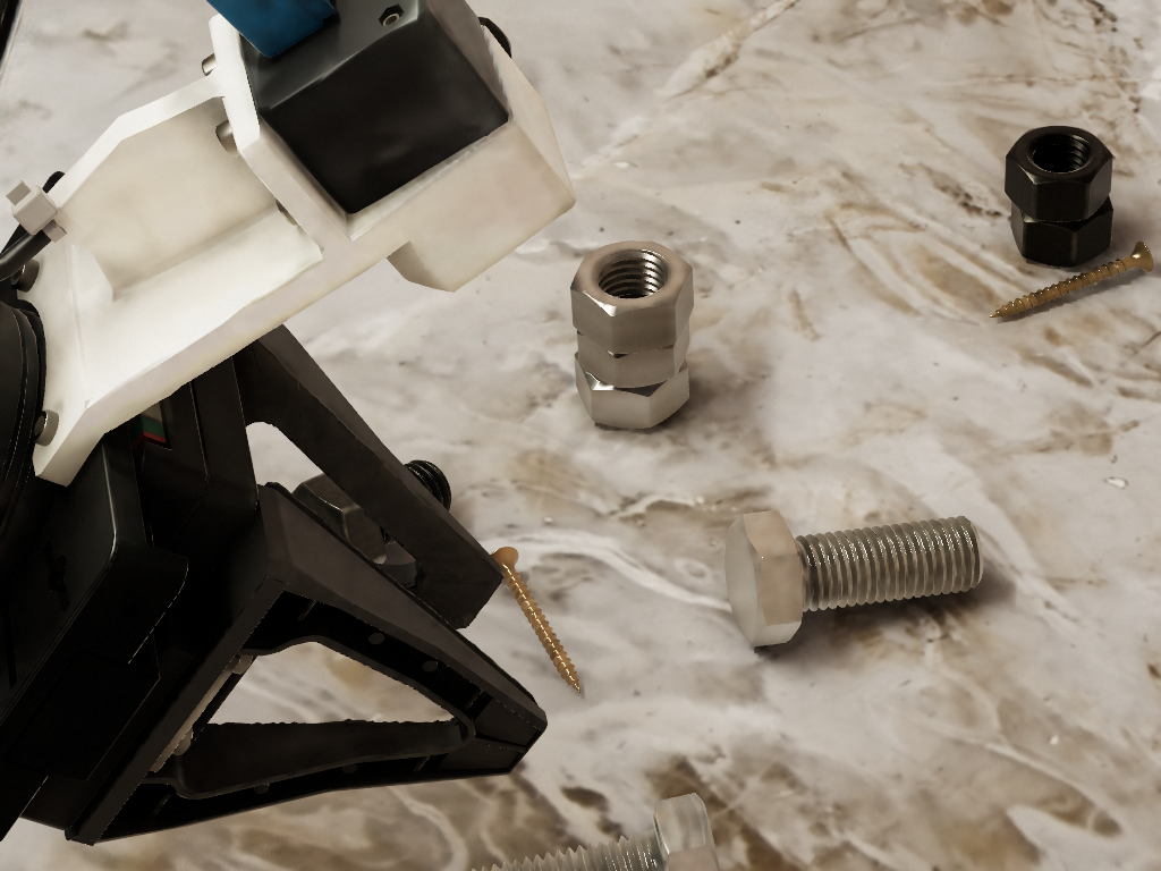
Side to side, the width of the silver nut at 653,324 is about 26 millimetres.
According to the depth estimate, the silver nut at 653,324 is 738 millimetres from the camera.
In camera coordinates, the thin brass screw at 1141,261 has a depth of 787 millimetres.
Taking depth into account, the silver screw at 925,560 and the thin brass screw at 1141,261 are 117 millimetres apart.
